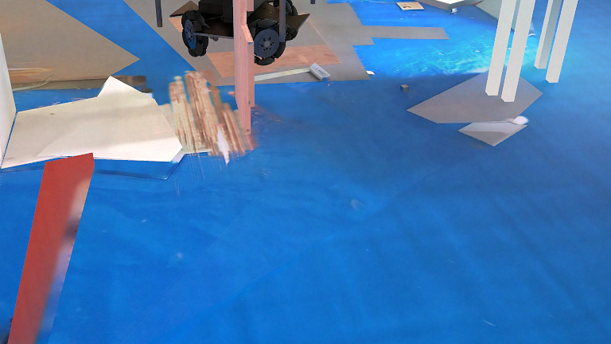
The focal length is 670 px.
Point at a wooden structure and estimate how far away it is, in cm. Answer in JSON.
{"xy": [243, 107], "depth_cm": 205.3}
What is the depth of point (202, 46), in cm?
246.6
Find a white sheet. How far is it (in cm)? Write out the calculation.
Pixel: (144, 134)
Edges: (14, 124), (165, 117)
Span in the image = √((165 - 14)² + (124 - 117)²) = 151 px
True span ≈ 47.6 cm
Depth = focal length × true span / span in the image = 670 × 47.6 / 151 = 211.2 cm
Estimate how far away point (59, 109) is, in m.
2.13
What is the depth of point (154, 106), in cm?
210.4
